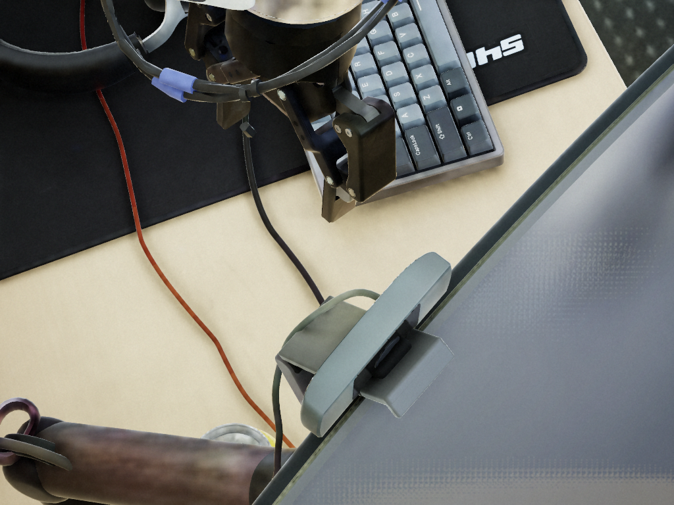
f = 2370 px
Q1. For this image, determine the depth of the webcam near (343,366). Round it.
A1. 1.0 m

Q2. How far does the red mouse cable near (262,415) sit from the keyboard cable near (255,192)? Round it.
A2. 0.2 m

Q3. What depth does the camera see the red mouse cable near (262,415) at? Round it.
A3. 1.6 m

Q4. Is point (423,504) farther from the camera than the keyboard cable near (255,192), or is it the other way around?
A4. the keyboard cable near (255,192)

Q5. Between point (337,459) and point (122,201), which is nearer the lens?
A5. point (337,459)

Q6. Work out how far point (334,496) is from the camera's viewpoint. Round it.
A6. 1.0 m

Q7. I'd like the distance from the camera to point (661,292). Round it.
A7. 1.2 m

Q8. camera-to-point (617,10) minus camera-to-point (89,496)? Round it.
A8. 1.3 m

